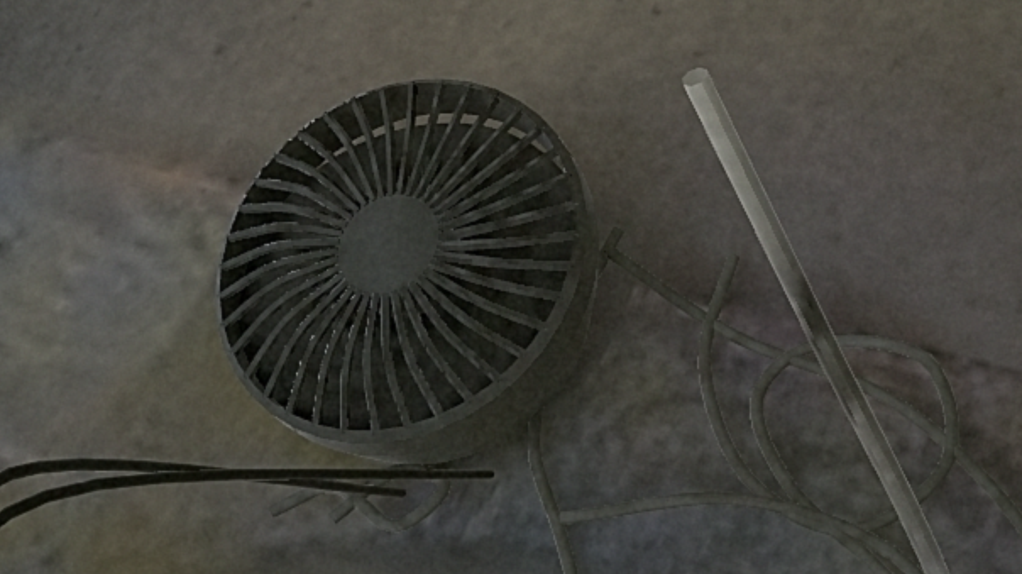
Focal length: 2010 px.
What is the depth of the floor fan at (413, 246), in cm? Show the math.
True size ~ 21.2 cm
Edges: (367, 458), (451, 79)
Size in pixels = sqrt((451 - 367)**2 + (458 - 79)**2) = 388 px
Depth = focal length * true size / size in pixels = 2010 * 21.2 / 388 = 109.8 cm
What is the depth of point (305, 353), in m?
1.020
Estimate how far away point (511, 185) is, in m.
1.082
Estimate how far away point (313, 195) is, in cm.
106.2
